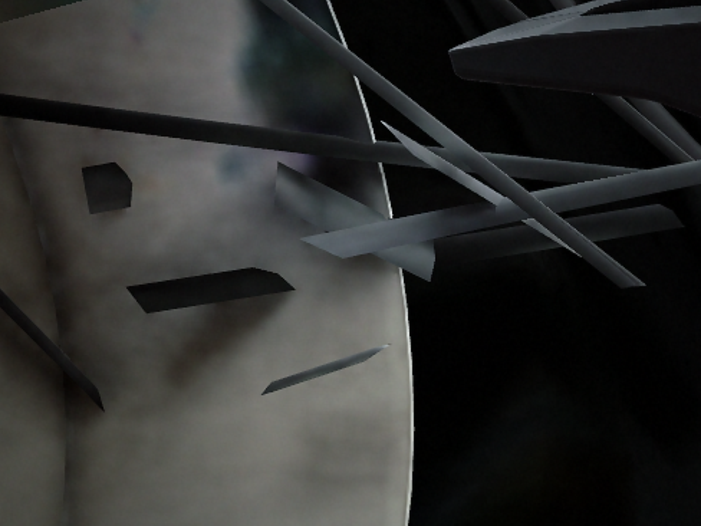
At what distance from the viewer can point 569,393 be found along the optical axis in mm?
491

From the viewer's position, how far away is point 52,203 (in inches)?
17.81

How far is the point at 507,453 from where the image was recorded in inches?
19.15

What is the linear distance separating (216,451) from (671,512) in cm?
11.2

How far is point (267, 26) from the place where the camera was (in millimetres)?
427

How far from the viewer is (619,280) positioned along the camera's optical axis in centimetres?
37.4

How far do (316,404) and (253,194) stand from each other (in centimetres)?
3.5

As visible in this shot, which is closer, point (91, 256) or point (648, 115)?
point (91, 256)

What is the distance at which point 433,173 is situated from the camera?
0.48 meters

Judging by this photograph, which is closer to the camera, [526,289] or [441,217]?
[441,217]

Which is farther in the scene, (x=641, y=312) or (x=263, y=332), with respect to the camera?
(x=641, y=312)

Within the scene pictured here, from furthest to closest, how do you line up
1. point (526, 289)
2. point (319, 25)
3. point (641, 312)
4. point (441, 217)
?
point (641, 312)
point (526, 289)
point (319, 25)
point (441, 217)

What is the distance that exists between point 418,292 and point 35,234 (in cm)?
6.8

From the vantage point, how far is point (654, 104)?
512 millimetres

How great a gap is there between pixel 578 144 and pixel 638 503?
2.72 inches

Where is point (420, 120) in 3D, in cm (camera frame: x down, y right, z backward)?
(-2.0, 1.0, -39.0)

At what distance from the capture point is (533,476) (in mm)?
488

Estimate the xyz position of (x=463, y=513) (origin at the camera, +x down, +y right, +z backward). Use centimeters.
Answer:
(4.3, 2.0, -48.8)

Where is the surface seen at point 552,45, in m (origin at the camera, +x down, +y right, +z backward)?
(-0.023, 0.021, -0.300)

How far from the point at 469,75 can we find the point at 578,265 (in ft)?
0.62

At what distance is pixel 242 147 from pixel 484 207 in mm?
51

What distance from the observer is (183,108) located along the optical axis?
0.44 meters

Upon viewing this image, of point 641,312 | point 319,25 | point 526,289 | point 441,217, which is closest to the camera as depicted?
point 441,217
